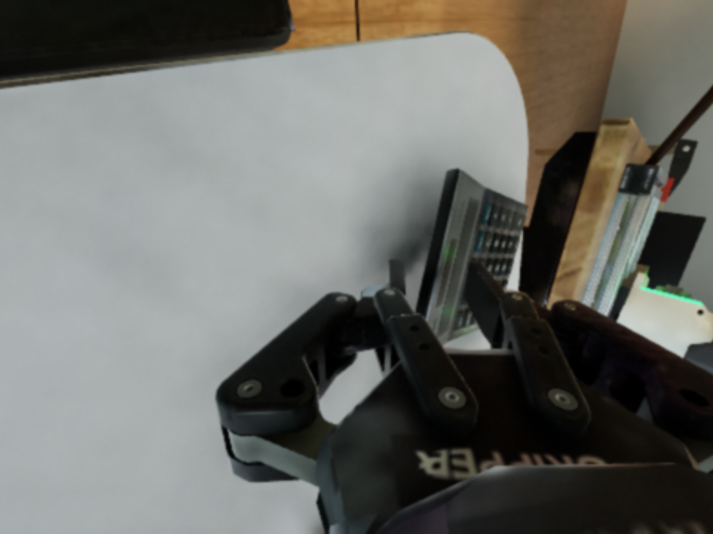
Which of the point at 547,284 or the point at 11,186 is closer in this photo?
the point at 11,186

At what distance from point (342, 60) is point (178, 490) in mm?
173

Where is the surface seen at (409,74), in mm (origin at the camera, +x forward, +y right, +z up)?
(140, 25, 88)

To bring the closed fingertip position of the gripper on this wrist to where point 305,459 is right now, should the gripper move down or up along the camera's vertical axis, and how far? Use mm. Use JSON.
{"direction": "down", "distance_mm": 38}

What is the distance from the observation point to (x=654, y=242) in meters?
0.651

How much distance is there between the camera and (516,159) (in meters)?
0.230

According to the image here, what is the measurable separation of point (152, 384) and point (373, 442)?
0.266ft

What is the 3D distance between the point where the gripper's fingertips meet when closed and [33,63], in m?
0.286

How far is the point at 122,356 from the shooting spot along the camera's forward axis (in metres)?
0.101

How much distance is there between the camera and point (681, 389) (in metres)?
0.073

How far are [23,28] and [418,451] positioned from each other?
12.54 inches

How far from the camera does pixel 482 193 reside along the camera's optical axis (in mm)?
176

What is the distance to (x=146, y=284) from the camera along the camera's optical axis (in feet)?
0.325

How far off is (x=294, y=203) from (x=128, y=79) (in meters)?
0.056

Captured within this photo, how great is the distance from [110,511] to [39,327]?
0.228 ft

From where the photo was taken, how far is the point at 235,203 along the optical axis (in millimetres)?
108

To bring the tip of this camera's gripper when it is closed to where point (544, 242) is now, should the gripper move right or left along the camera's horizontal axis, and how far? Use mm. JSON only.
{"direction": "right", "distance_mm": 245}

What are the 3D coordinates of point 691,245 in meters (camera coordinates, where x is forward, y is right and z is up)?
(0.604, 0.731, 0.047)

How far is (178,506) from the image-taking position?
12.7cm

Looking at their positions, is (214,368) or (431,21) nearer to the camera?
(214,368)

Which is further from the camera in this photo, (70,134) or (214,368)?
(214,368)

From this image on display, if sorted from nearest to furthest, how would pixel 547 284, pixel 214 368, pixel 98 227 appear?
1. pixel 98 227
2. pixel 214 368
3. pixel 547 284

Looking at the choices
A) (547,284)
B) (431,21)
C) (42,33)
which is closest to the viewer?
(42,33)

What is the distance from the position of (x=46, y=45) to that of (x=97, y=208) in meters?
0.223

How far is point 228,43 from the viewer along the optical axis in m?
0.281

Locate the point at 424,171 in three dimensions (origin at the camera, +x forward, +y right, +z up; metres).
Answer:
(0.164, 0.038, 0.052)

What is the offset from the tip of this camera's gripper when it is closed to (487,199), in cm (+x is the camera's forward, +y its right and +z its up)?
(1.9, 4.0, 4.7)
